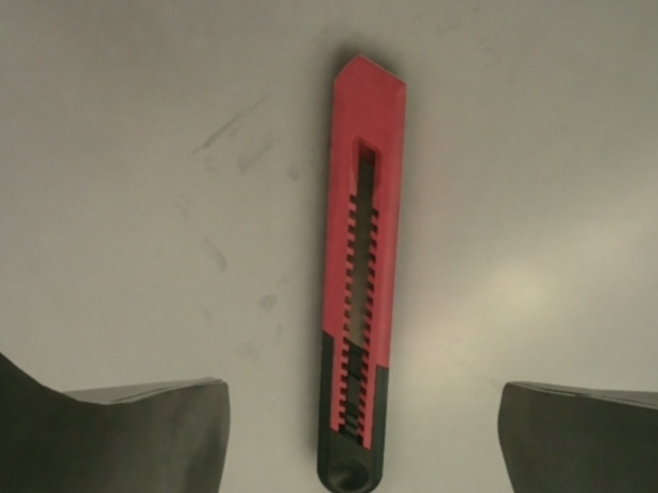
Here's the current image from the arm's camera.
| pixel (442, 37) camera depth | 17.3 cm |
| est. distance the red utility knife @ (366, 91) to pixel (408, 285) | 7.0 cm |
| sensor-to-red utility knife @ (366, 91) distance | 16.8 cm |
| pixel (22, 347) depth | 21.4 cm |
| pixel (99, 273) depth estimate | 20.3 cm |
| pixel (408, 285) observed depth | 20.0 cm |
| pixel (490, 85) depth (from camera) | 17.7 cm |
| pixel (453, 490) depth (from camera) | 22.9 cm |
